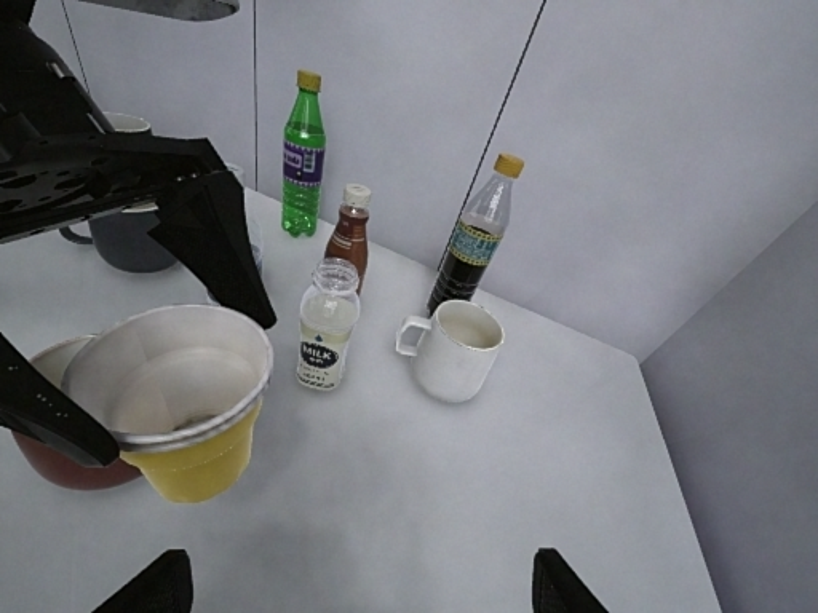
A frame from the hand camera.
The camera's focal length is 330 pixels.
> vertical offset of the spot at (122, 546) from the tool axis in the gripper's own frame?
Down 103 mm.
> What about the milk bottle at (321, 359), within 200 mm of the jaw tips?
No.
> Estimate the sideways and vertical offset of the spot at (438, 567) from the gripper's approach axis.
Right 37 mm, then down 153 mm.
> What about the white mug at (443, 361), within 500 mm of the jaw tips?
Yes.
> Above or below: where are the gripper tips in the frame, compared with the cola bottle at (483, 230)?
Below.
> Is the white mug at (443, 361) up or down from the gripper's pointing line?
Down.
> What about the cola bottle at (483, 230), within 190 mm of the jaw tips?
No.
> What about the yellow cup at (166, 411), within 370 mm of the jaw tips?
Yes.
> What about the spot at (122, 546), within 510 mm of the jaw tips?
Yes.
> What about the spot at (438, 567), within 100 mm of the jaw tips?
No.
